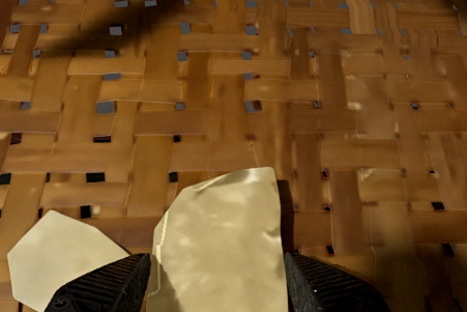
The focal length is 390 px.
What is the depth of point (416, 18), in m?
0.30
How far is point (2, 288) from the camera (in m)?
0.22
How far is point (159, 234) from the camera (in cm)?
19.9
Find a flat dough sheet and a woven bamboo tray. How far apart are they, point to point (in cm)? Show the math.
Flat dough sheet: at (214, 242), depth ≈ 19.9 cm
Woven bamboo tray: at (362, 147), depth ≈ 25.5 cm
Difference in the image plane ≈ 11.2 cm
Depth difference = 25.5 - 19.9 = 5.6 cm
Straight-line distance = √(difference in the image plane² + depth difference²) = √(11.2² + 5.6²) = 12.5 cm
